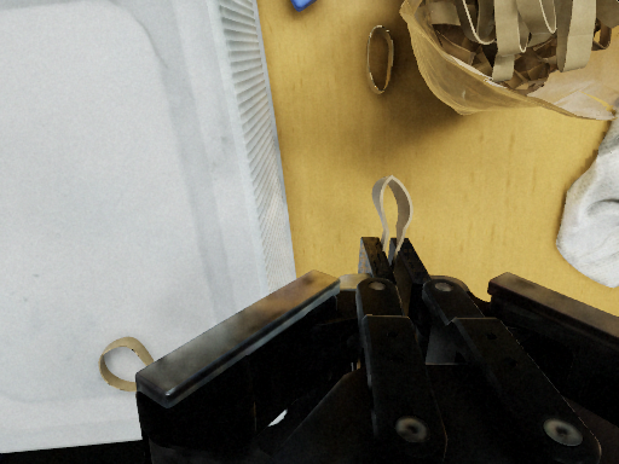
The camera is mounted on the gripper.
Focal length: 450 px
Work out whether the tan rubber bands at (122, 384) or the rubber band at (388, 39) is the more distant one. The rubber band
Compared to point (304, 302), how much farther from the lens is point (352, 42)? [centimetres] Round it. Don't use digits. Twenty-nine centimetres
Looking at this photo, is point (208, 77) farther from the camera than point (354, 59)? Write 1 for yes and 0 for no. 0
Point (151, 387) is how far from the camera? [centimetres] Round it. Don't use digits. Eight centimetres
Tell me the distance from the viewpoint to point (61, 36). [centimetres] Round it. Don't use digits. Twenty-six centimetres
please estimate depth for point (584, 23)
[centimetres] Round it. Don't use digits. Twenty-four centimetres
